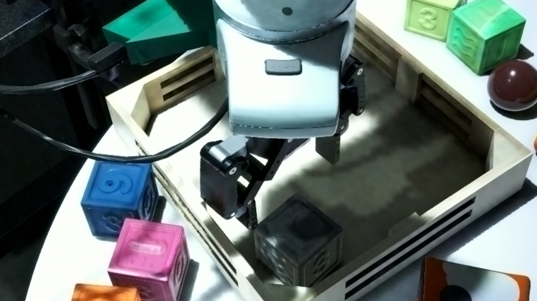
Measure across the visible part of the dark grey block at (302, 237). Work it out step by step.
Real size ~ 7.3 cm
Endpoints: (271, 273), (325, 213)
Apparent size = sqrt((325 - 271)**2 + (273 - 213)**2) = 81 px
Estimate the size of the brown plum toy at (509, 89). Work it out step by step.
Real size ~ 5.2 cm
Endpoints: (495, 104), (534, 66)
Apparent size = sqrt((534 - 495)**2 + (104 - 66)**2) = 54 px
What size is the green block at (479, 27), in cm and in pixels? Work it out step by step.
Real size ~ 8.3 cm
Endpoints: (458, 8), (513, 58)
Apparent size = sqrt((513 - 458)**2 + (58 - 8)**2) = 74 px
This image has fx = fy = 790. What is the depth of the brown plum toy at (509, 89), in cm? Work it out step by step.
Depth = focal length * real size / apparent size = 790 * 5.2 / 54 = 76.1 cm
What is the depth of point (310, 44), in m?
0.445
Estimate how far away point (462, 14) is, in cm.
82.0
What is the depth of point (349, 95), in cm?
61.2
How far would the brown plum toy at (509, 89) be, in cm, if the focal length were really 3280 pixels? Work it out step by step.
Depth = focal length * real size / apparent size = 3280 * 5.2 / 54 = 315.9 cm
